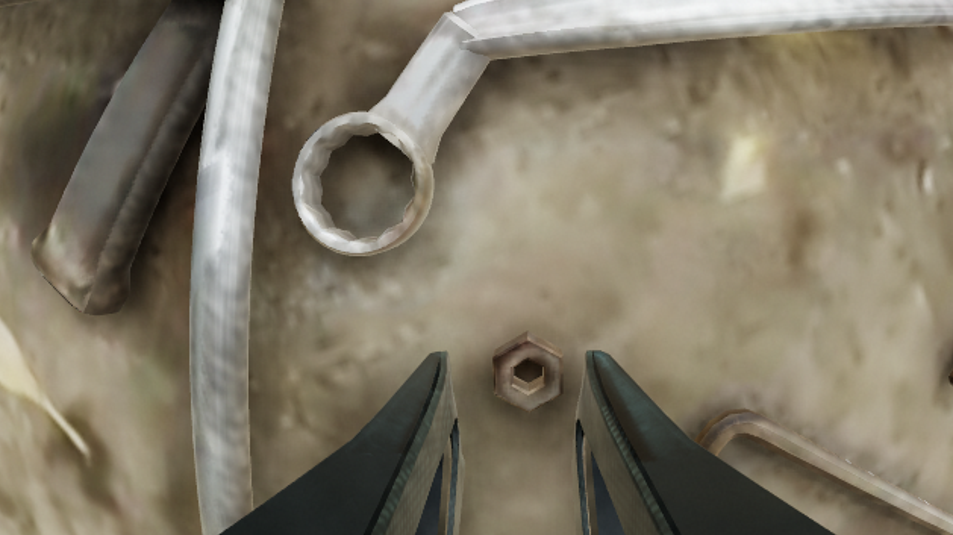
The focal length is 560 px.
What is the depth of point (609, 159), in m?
0.107
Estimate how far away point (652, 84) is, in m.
0.107
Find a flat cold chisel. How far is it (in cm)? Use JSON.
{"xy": [158, 132], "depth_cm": 9.8}
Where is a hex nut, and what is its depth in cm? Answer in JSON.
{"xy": [502, 385], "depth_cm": 10.2}
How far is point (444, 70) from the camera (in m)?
0.094
